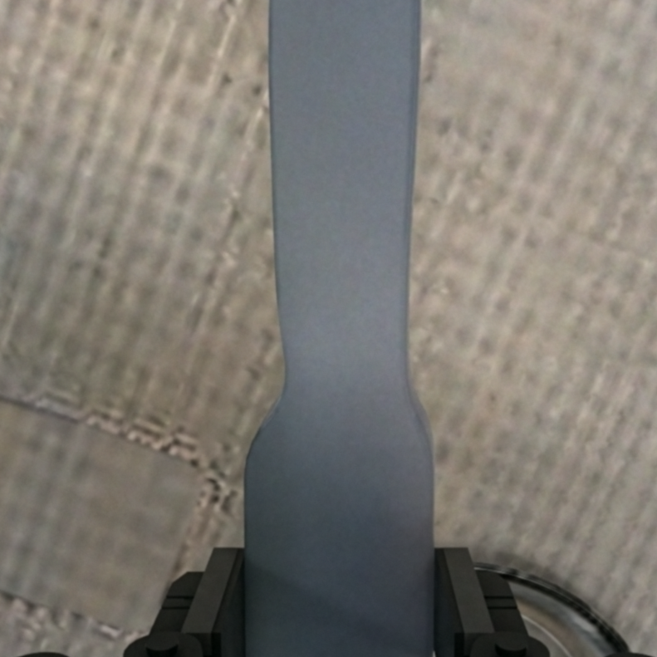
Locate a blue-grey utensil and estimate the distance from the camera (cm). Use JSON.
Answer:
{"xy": [337, 126], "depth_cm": 16.1}

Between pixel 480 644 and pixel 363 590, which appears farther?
pixel 363 590

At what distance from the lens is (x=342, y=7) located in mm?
157

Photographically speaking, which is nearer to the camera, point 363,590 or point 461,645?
point 461,645

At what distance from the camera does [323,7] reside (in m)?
0.157

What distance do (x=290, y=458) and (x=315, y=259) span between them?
0.127 feet

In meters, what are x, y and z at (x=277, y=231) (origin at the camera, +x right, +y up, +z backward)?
(-0.009, 0.018, -0.165)

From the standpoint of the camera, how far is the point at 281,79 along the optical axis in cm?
16.0

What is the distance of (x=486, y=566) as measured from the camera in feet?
0.937

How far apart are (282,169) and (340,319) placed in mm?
30

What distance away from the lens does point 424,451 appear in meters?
0.171

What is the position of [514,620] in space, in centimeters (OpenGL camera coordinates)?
(3.3, -5.2, -15.8)

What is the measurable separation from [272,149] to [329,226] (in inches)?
0.68

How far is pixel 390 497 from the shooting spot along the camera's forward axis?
0.173 m

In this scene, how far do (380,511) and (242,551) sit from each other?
29mm

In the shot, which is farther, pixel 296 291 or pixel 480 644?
pixel 296 291

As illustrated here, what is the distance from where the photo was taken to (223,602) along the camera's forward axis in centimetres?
15.8

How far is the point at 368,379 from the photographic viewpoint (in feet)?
0.553
